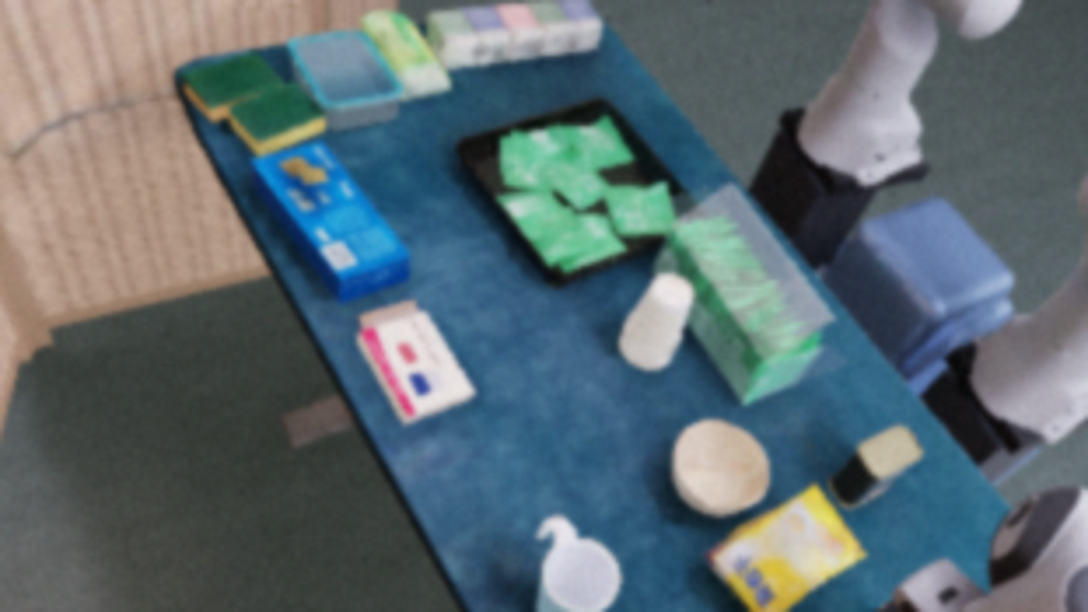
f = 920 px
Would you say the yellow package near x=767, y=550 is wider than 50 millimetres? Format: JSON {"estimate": true}
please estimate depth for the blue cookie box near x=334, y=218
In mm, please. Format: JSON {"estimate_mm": 1128}
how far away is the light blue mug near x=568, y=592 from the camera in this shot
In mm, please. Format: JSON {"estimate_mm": 1002}
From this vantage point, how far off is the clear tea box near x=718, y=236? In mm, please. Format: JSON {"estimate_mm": 1182}
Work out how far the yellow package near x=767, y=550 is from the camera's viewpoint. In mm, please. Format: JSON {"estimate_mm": 1030}
